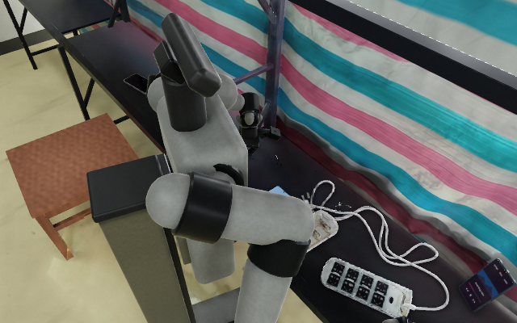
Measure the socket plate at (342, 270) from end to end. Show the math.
Actual span ≈ 26.3 cm
Endpoints: (322, 269), (414, 309)
Span in pixels = √((414 − 322)² + (309 − 269)²) = 100 px
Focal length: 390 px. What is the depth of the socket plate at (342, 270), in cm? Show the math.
Distance = focal length × actual span / span in pixels = 390 × 26.3 / 100 = 102.6 cm
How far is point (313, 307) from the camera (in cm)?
106.5
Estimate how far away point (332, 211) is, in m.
1.278
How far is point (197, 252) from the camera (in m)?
0.763
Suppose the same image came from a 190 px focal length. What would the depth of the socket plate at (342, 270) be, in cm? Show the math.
Distance = focal length × actual span / span in pixels = 190 × 26.3 / 100 = 50.0 cm
